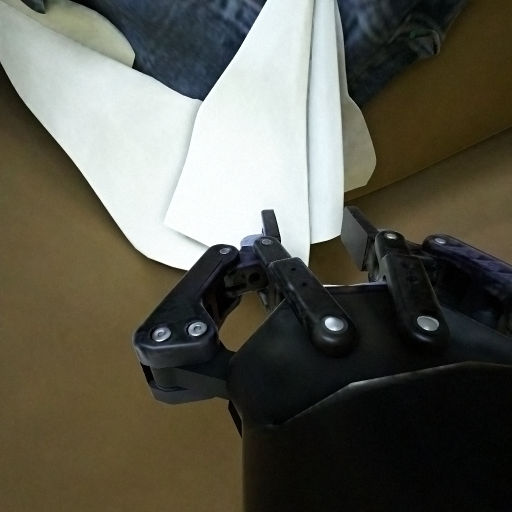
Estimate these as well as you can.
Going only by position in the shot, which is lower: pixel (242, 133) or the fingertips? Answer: the fingertips
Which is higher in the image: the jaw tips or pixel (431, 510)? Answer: the jaw tips
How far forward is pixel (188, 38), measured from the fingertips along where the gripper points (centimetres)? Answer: 5.9
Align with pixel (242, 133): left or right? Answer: left
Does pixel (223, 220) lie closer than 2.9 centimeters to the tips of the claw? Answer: no
